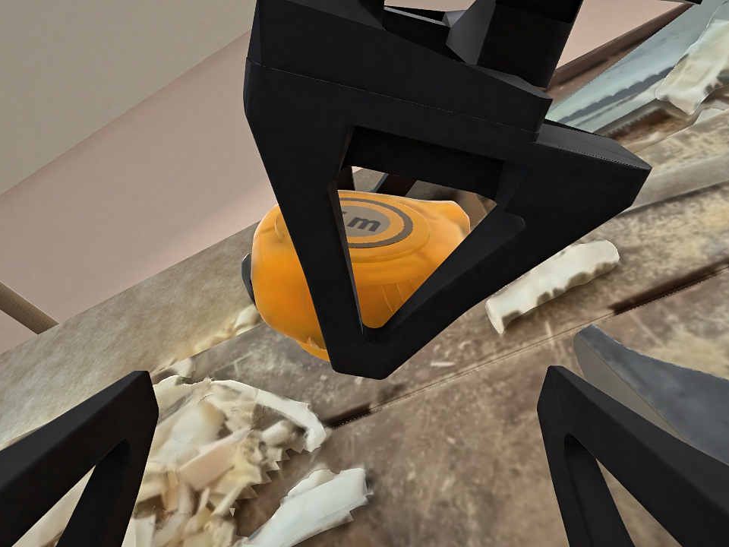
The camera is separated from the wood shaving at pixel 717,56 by 0.413m.
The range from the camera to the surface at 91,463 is 0.087m.
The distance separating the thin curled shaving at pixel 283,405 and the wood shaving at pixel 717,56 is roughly 0.455m.
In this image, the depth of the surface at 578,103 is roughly 0.481m.
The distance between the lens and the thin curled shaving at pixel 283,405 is 0.346m.
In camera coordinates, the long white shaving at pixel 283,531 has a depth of 0.284m.
